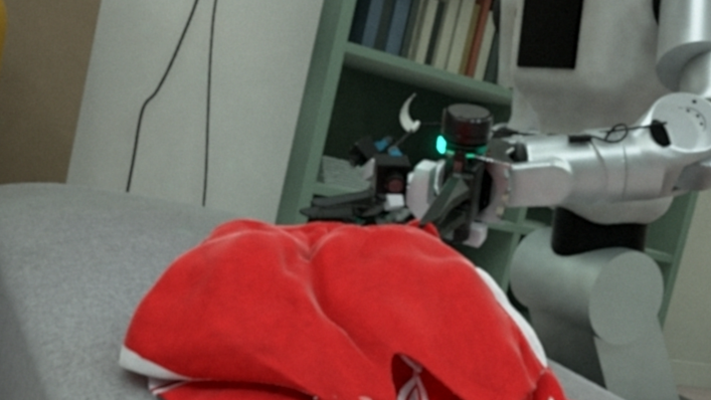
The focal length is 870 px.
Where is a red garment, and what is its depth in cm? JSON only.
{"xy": [308, 338], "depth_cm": 52.8}
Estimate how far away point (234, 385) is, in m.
0.528
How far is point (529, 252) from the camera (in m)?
1.183
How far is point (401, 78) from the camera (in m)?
2.322
